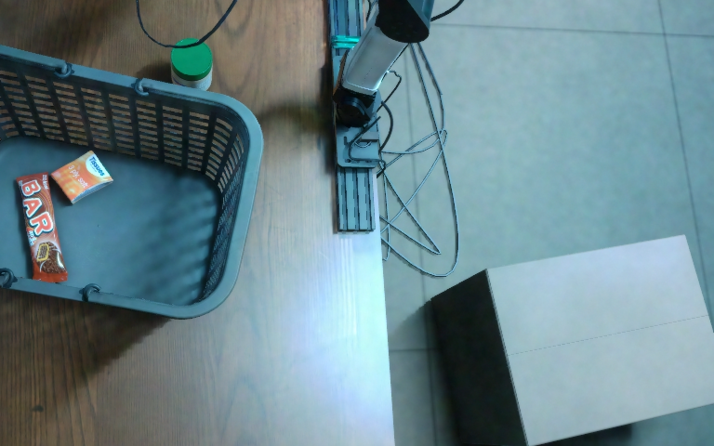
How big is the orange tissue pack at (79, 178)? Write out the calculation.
Physical size: about 7.0 cm
Opposite edges: (61, 189), (103, 165)
Size in the image = sqrt((103 - 61)^2 + (189 - 165)^2) = 48 px
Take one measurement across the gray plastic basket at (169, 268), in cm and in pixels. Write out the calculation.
Physical size: about 30.0 cm
Opposite edges: (94, 304), (135, 78)
Size in the image = sqrt((135 - 94)^2 + (304 - 78)^2) = 230 px
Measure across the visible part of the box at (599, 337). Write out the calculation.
Physical size: about 62.8 cm
Opposite edges: (446, 371), (708, 313)
Size in the image = sqrt((708 - 446)^2 + (371 - 313)^2) = 268 px
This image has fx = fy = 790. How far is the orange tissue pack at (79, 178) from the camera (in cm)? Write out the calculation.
Depth = focal length * physical size / size in the image = 790 * 7.0 / 48 = 115.2 cm
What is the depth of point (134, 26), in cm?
134.1
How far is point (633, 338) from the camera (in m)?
1.729
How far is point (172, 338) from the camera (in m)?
1.228
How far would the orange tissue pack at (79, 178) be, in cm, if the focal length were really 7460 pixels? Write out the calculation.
Depth = focal length * physical size / size in the image = 7460 * 7.0 / 48 = 1087.9 cm
